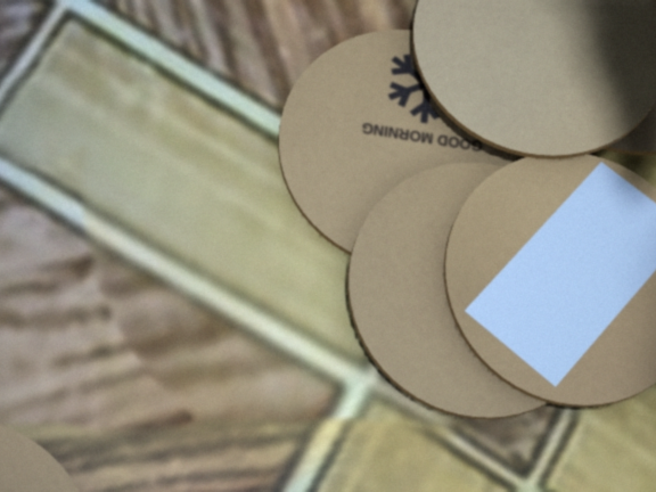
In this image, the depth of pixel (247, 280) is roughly 50.4 centimeters.
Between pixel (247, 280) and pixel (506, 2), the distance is 8.1 centimeters.
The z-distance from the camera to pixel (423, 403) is 49.6 centimeters.
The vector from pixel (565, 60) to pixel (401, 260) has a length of 5.6 centimeters.
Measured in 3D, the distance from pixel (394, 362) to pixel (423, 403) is 1.0 centimeters.
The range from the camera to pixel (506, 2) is 52.5 centimeters.
